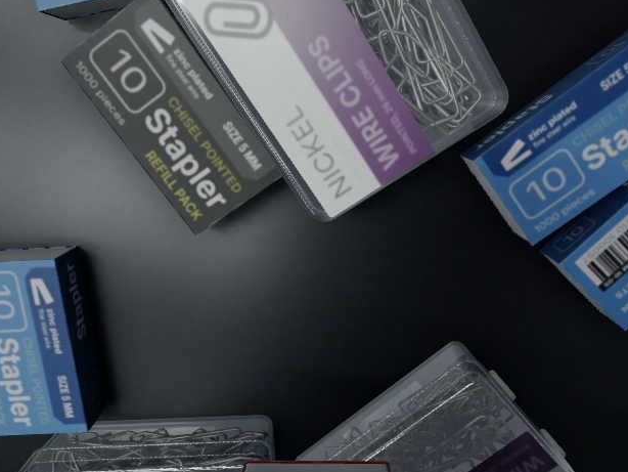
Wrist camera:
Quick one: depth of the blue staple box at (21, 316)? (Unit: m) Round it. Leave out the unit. 0.13
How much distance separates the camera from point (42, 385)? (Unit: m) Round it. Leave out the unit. 0.14
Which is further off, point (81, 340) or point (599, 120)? point (81, 340)
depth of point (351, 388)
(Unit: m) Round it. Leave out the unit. 0.15
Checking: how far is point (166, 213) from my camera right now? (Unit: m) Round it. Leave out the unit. 0.14
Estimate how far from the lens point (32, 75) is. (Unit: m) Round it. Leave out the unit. 0.13
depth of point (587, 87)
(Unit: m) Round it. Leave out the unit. 0.12
